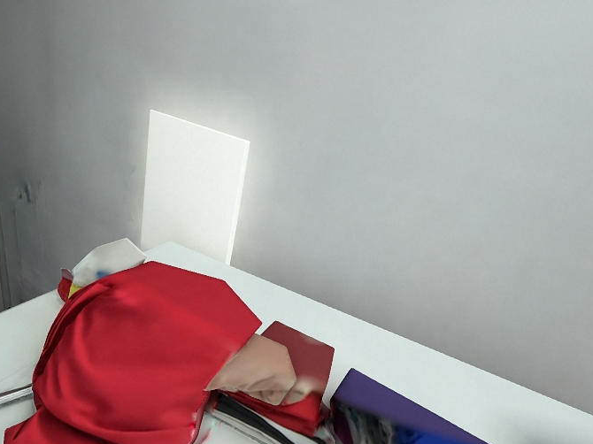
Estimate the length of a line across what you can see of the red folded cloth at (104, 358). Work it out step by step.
Real size: about 21.9 cm
Edges: (50, 328), (203, 415)
Apparent size = sqrt((203 - 50)^2 + (415 - 328)^2) = 176 px
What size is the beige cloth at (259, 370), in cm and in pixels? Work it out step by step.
Real size: about 9.0 cm
Edges: (240, 397), (279, 344)
Apparent size = sqrt((279 - 240)^2 + (397 - 344)^2) = 66 px
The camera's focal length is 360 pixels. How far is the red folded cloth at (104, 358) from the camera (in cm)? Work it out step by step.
Distance = focal length * real size / apparent size = 360 * 21.9 / 176 = 44.8 cm
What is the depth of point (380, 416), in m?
0.439
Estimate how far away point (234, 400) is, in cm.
45.1
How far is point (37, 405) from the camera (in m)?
0.402
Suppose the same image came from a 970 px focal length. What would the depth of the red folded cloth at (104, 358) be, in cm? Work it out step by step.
Distance = focal length * real size / apparent size = 970 * 21.9 / 176 = 120.7 cm
